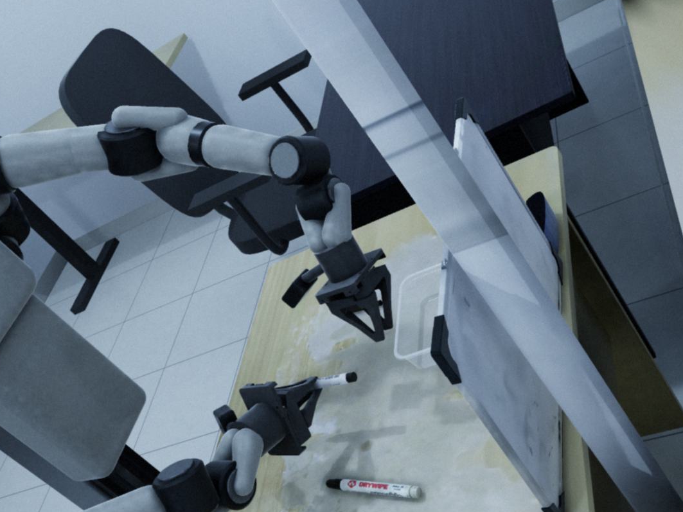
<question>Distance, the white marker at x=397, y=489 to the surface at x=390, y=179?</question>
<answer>0.729 metres</answer>
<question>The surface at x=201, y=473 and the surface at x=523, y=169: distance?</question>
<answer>0.737 metres</answer>
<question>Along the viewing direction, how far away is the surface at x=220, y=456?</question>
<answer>1.040 metres</answer>
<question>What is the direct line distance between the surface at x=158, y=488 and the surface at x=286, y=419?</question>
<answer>0.188 metres</answer>
